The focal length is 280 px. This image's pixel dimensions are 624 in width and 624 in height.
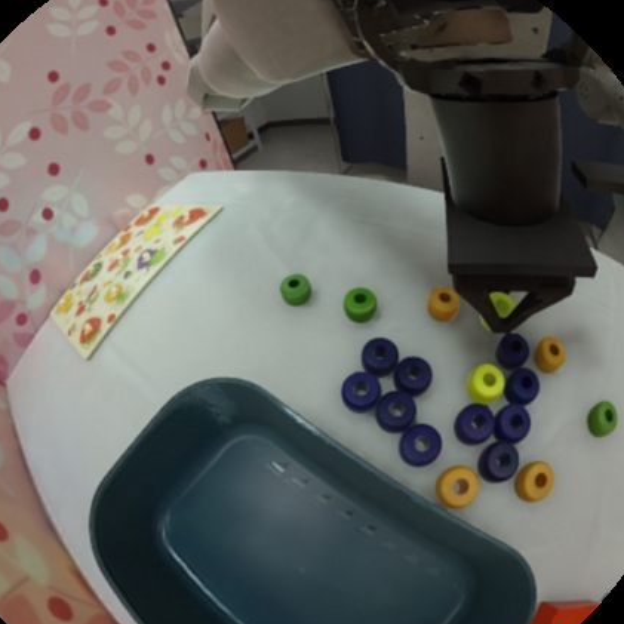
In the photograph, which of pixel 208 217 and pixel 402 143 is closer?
pixel 208 217

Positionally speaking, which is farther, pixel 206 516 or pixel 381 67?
pixel 381 67

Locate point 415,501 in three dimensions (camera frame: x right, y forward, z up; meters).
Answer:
(0.047, 0.099, -0.082)

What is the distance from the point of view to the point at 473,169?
0.090 m

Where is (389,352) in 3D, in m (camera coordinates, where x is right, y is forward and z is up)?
(0.055, 0.195, -0.028)

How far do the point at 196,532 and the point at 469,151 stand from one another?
0.266 meters

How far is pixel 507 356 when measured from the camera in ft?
0.575

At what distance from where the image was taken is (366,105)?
1374 mm

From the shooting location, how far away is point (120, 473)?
0.128m

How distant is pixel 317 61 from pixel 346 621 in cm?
31.2

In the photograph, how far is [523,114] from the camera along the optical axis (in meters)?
0.060

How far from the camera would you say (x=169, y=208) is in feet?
1.481

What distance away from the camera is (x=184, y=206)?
1.434ft

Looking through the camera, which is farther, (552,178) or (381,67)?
(381,67)

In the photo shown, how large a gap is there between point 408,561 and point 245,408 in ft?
0.484

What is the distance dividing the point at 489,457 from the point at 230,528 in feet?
0.581

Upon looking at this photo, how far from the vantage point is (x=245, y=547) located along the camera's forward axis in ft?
0.450
